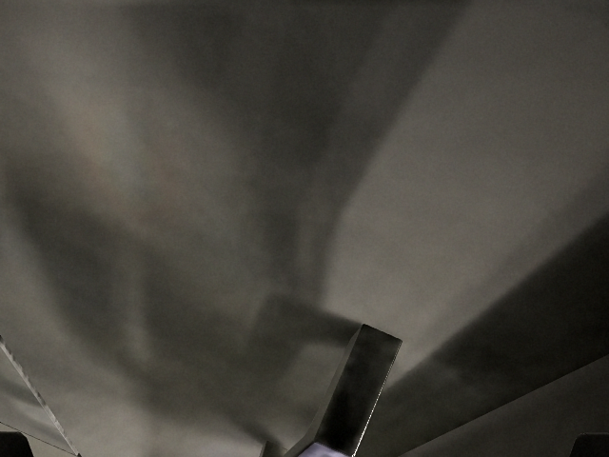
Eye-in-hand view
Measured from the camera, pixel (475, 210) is 10.5 centimetres away.
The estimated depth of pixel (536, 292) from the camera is 11.8 centimetres.
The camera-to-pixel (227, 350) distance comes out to 20.9 centimetres.
